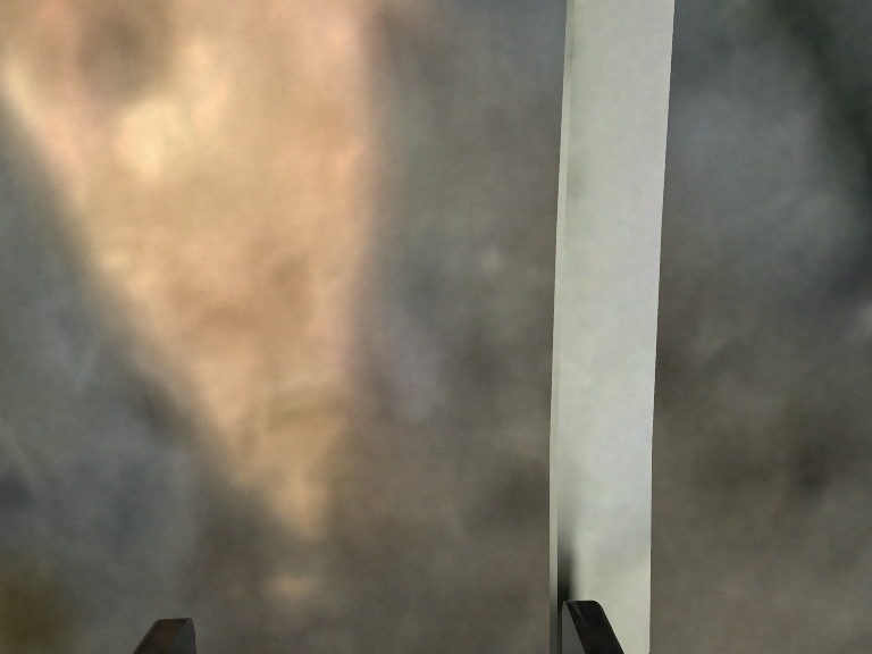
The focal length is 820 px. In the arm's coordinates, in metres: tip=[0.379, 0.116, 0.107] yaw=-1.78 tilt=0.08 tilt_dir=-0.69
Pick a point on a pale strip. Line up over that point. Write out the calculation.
Pale strip: pixel (608, 278)
Where the gripper would land: (387, 520)
Offset right in the picture ~ 0.062 m
Offset up in the picture ~ 0.068 m
Picture right, in the arm's axes = (cos(yaw), sin(yaw)) = (cos(-1.78), sin(-1.78)) = (-0.208, -0.978)
Picture up, in the arm's axes = (-sin(yaw), cos(yaw)) = (0.978, -0.208)
Move = offset right * picture right + offset up * picture up = 0.062 * (-0.208, -0.978) + 0.068 * (0.978, -0.208) = (0.054, -0.075) m
Goal = tip + move = (0.379, 0.116) + (0.054, -0.075) = (0.433, 0.041) m
Length of the move = sqrt(0.054**2 + (-0.075)**2) = 0.092 m
Lined up before moving (within 0.02 m)? 0.092 >= 0.02, so no
